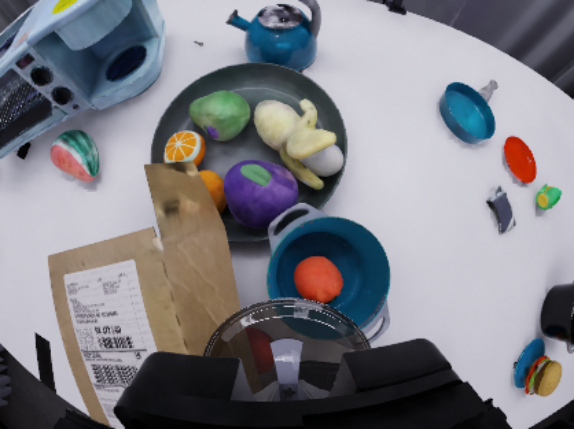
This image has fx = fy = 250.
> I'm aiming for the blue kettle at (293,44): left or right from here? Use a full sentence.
Horizontally, the blue kettle at (293,44) is offset from the gripper to the right.
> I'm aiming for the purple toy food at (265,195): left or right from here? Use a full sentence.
Horizontally, the purple toy food at (265,195) is offset from the gripper to the left.
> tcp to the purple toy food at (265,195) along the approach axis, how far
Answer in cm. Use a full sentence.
In the gripper's forward direction, the gap from the tips to the purple toy food at (265,195) measures 13.9 cm.
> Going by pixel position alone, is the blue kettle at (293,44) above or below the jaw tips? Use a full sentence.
The blue kettle at (293,44) appears above the jaw tips in the photo.
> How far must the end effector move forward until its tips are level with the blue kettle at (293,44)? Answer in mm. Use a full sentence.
The gripper's remaining advance to be level with the blue kettle at (293,44) is 241 mm.
